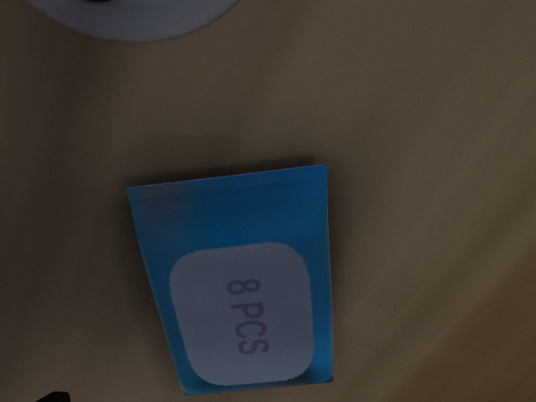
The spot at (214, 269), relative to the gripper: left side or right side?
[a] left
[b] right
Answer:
a
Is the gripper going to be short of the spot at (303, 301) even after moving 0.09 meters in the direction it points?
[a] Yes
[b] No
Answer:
b
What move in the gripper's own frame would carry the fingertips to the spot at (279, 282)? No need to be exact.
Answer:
right: 0.00 meters; up: 0.00 meters; forward: 0.05 meters
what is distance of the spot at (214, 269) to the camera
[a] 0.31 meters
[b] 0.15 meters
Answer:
b
